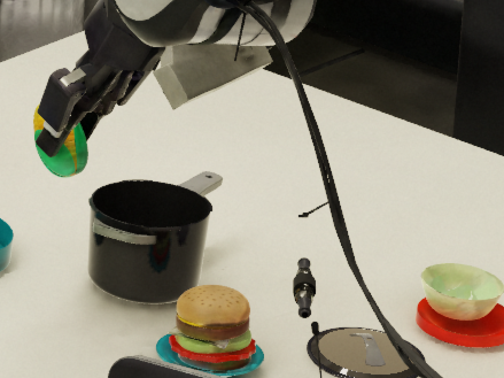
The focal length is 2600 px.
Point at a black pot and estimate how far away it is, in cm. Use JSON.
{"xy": [147, 229], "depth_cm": 243.0}
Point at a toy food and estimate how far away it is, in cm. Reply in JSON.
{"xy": [196, 299], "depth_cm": 235.3}
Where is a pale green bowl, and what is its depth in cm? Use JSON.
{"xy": [466, 302], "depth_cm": 251.4}
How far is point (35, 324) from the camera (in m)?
2.407
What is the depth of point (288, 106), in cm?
298.3
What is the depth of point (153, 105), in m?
2.918
